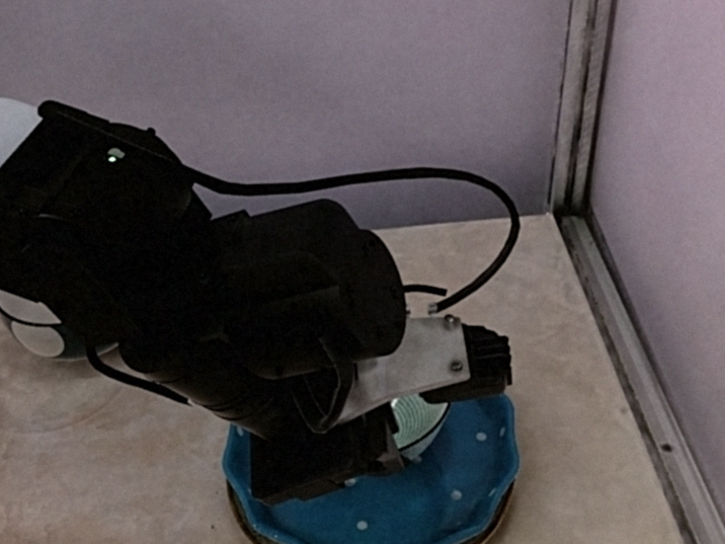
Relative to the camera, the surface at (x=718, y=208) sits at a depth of 61.9 centimeters.
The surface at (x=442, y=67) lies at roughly 83.3 centimeters from the camera.
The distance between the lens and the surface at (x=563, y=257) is 83.3 centimeters.
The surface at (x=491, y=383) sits 49.1 centimeters from the camera.
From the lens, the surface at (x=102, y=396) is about 73.7 centimeters away.
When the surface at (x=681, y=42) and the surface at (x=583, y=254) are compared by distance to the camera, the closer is the surface at (x=681, y=42).
